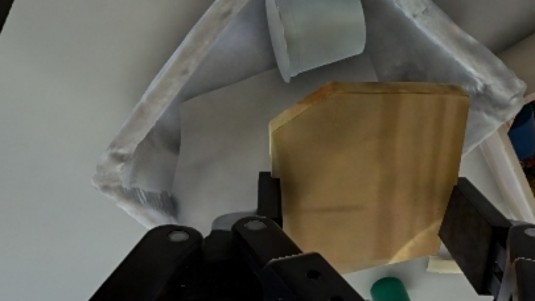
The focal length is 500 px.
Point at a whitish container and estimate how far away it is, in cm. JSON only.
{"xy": [338, 20], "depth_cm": 25.7}
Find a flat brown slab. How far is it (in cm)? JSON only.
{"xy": [379, 152], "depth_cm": 15.1}
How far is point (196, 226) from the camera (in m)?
0.265
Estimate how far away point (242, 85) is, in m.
0.305
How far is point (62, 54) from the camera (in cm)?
30.8
